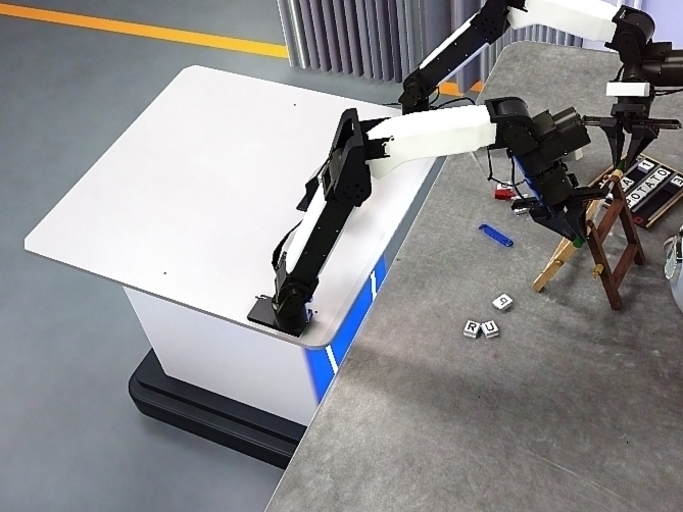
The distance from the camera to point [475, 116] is 1.21 m.
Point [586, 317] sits 1.47 m from the camera.
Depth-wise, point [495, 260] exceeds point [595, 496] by 0.33 m.
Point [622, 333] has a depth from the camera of 1.44 m.
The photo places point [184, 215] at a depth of 1.76 m.
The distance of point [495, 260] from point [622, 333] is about 0.27 m.
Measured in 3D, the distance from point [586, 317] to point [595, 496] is 0.34 m.
